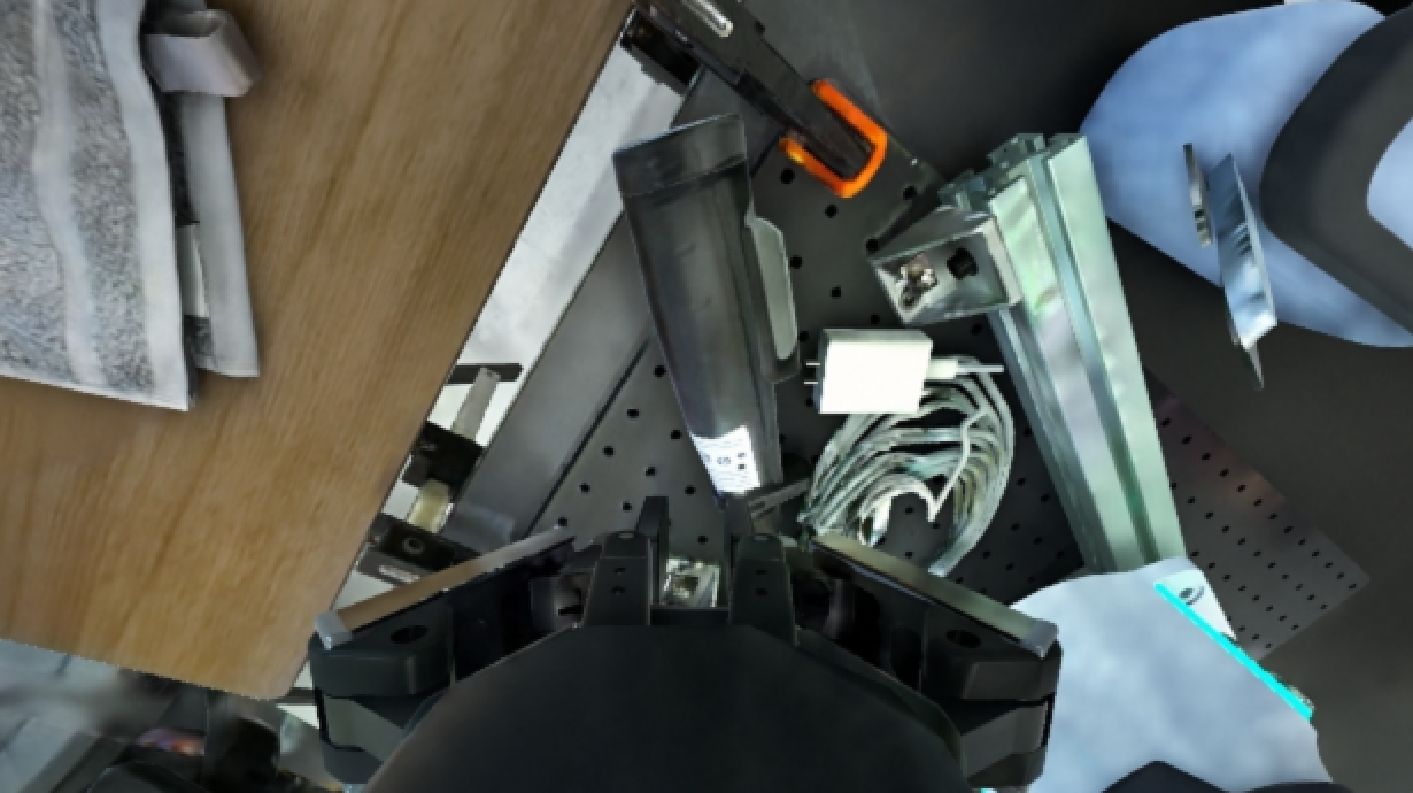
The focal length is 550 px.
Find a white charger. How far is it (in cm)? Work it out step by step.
Location: (878, 371)
Opposite edges: (815, 371), (1001, 371)
Apparent span = 1001 - 815 = 186 px
Real span ≈ 9.2 cm
Distance from the camera = focal length × real span / apparent span = 550 × 9.2 / 186 = 27.2 cm
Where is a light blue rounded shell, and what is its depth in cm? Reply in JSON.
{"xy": [1276, 175], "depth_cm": 17.0}
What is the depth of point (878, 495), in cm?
30.2
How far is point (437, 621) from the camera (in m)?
0.10
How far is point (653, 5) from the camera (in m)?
0.17
